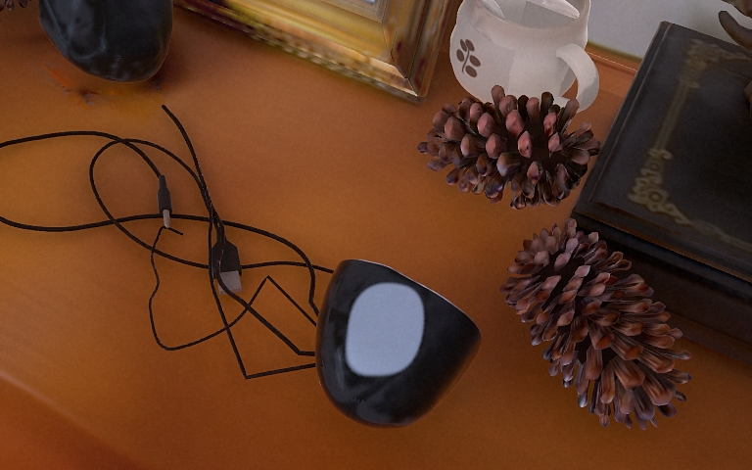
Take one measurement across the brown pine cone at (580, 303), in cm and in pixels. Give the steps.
True span ≈ 10.5 cm
Endpoints: (532, 236), (661, 414)
Span in pixels = sqrt((661 - 532)^2 + (414 - 236)^2) = 220 px
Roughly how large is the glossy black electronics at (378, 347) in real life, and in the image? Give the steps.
True span ≈ 7.2 cm
Endpoints: (318, 315), (453, 388)
Span in pixels = sqrt((453 - 318)^2 + (388 - 315)^2) = 153 px
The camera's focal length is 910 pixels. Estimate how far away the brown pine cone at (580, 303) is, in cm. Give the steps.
Depth = focal length * true span / span in pixels = 910 * 10.5 / 220 = 43.4 cm
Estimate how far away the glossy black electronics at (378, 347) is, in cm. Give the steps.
Depth = focal length * true span / span in pixels = 910 * 7.2 / 153 = 42.8 cm
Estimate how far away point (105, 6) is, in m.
0.560
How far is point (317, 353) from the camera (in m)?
0.422
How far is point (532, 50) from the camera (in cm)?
56.6
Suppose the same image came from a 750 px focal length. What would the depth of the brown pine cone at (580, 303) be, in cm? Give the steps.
Depth = focal length * true span / span in pixels = 750 * 10.5 / 220 = 35.8 cm
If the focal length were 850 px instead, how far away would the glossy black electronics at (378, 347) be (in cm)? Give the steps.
Depth = focal length * true span / span in pixels = 850 * 7.2 / 153 = 40.0 cm
